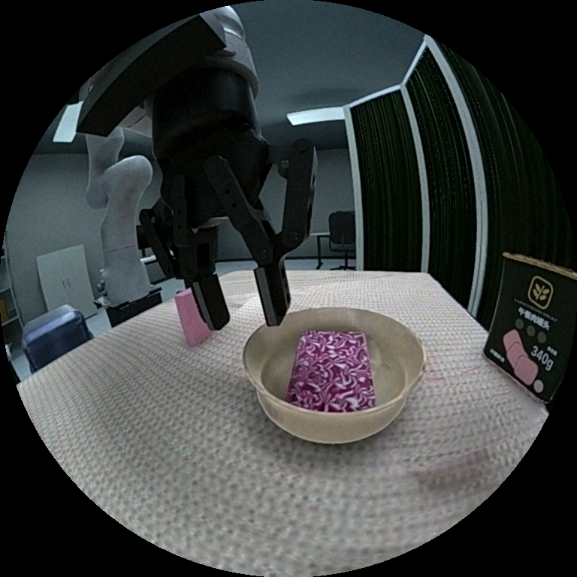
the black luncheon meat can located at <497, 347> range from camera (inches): 4
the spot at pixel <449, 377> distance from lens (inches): 5
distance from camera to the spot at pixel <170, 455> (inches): 3
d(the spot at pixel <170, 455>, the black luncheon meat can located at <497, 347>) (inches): 12
